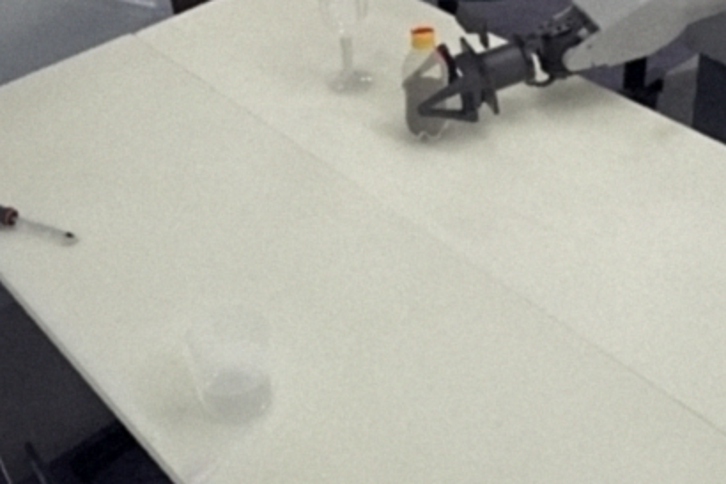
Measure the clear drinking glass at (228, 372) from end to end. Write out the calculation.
True size ≈ 10.9 cm
Endpoints: (225, 306), (231, 421)
Size in the image = √((231 − 225)² + (421 − 306)²) = 115 px
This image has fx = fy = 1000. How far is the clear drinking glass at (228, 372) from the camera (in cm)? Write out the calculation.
Depth = focal length × true size / size in the image = 1000 × 10.9 / 115 = 94.8 cm
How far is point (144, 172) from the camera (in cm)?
131.0
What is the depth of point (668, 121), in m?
1.344
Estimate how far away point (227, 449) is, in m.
0.941
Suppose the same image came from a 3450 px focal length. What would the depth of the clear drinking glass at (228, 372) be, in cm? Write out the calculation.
Depth = focal length × true size / size in the image = 3450 × 10.9 / 115 = 327.0 cm
